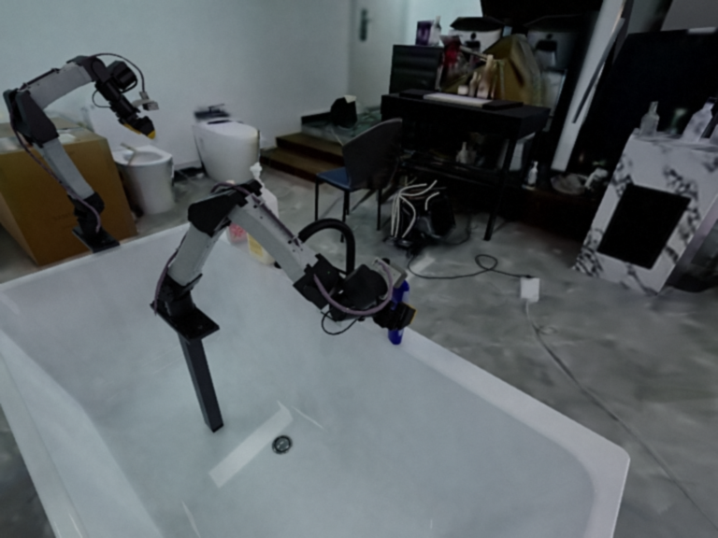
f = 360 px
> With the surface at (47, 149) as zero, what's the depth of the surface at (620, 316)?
0.90 m
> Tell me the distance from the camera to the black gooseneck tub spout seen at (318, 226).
0.82 m
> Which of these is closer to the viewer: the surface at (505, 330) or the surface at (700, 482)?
the surface at (700, 482)
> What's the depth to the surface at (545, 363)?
1.66 m
